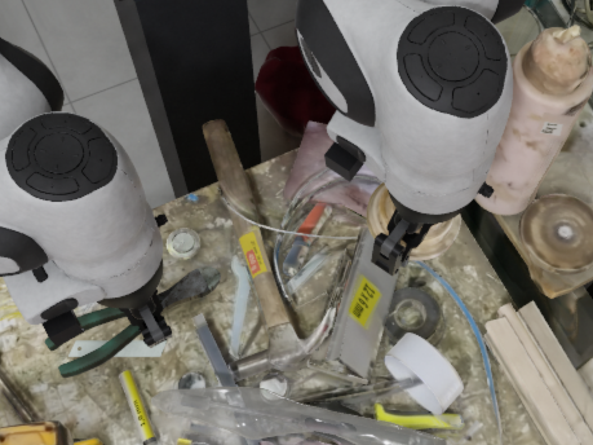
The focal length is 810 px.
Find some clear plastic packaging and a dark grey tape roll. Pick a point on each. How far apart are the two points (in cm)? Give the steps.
Clear plastic packaging: at (244, 418), depth ≈ 84.2 cm
Dark grey tape roll: at (394, 329), depth ≈ 92.2 cm
Difference in the image plane ≈ 17.7 cm
Depth difference = 92.2 − 84.2 = 8.0 cm
Straight-line distance = √(difference in the image plane² + depth difference²) = √(17.7² + 8.0²) = 19.4 cm
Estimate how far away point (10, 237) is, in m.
0.579
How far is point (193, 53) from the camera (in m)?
1.087
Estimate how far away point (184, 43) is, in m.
1.059
